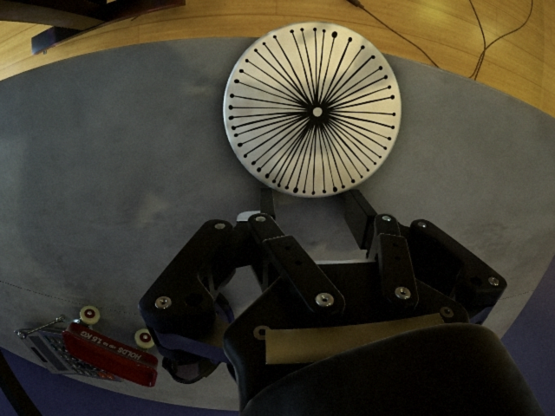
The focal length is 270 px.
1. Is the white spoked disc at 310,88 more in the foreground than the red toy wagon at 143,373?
Yes.
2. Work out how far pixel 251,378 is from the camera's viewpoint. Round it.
6 centimetres.
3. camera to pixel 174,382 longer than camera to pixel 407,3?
No.
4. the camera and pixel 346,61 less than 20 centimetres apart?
Yes.
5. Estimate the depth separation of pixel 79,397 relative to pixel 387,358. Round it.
26 centimetres.
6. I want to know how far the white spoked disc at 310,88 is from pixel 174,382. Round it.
36 centimetres.
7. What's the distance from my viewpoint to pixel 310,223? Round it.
18 centimetres.
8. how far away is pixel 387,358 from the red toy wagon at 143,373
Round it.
28 centimetres.
